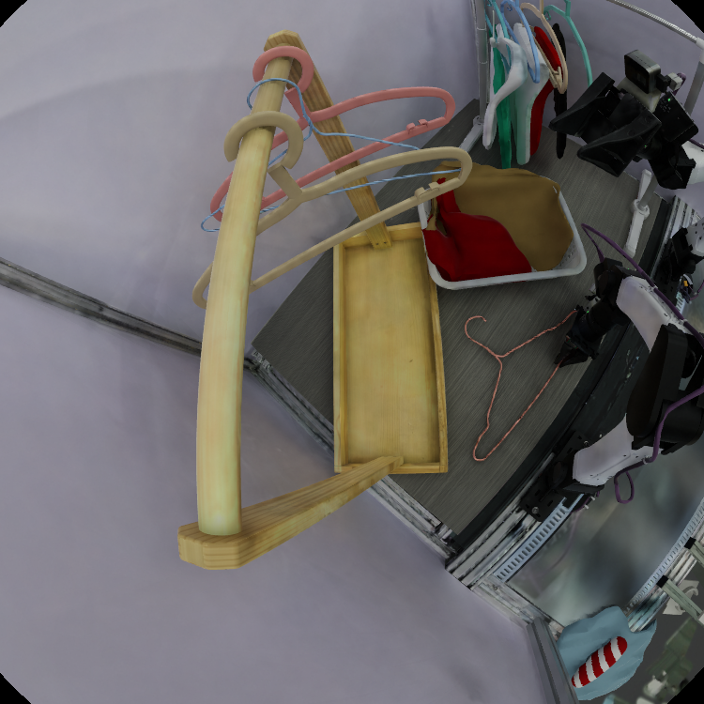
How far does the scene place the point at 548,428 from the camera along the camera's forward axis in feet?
2.009

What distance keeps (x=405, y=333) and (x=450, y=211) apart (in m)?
0.305

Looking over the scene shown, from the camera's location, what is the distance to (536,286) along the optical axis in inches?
26.53

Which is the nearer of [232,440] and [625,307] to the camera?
[232,440]

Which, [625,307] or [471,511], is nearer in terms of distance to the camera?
[625,307]

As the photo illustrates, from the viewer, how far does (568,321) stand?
0.635m

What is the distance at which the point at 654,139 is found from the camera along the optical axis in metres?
0.241

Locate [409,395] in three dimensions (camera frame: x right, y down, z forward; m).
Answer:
(0.127, 0.096, 0.711)

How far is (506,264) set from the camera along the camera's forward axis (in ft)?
2.112

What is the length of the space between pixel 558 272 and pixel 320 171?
0.499 m

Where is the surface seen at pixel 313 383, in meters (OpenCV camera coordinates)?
(-0.092, 0.076, 0.789)

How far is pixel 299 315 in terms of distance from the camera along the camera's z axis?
842mm

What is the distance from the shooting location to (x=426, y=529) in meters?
0.675

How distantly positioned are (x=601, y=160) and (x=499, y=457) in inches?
22.78

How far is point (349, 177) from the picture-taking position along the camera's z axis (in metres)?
0.318

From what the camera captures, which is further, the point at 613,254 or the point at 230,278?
the point at 613,254

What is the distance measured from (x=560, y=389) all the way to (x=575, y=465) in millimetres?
227
